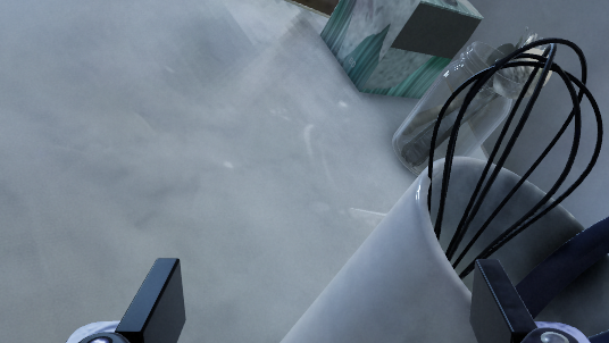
Question: Of the two, point (x=391, y=239) and the black wire whisk at (x=550, y=65), which one is farther back?
Answer: Point (x=391, y=239)

Question: What is the depth value of point (x=444, y=174) (m)? No need to be exact.
Answer: Approximately 0.23 meters

Question: Can you tell how far point (x=116, y=294) is from the camera (m)? No need to be exact.
Answer: Approximately 0.35 meters

Question: Which has the larger distance to the camera, point (x=140, y=82) or point (x=40, y=252)?
Answer: Point (x=140, y=82)

